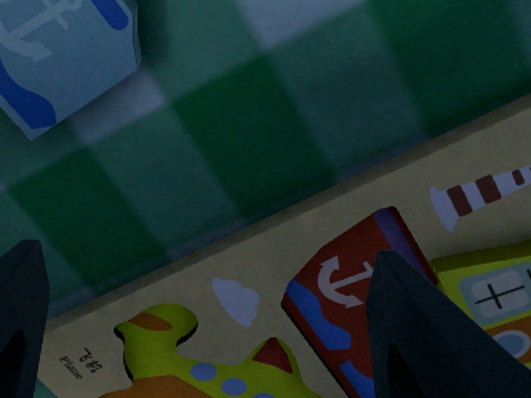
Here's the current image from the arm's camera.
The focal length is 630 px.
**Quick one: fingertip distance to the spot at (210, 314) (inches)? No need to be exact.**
I estimate 3 in.

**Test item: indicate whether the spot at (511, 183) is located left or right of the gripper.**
Hmm, right.

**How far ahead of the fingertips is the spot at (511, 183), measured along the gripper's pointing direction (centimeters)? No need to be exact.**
5 cm in the pointing direction.

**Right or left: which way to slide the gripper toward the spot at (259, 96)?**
My answer: right.

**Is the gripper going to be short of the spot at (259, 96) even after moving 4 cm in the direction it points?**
yes

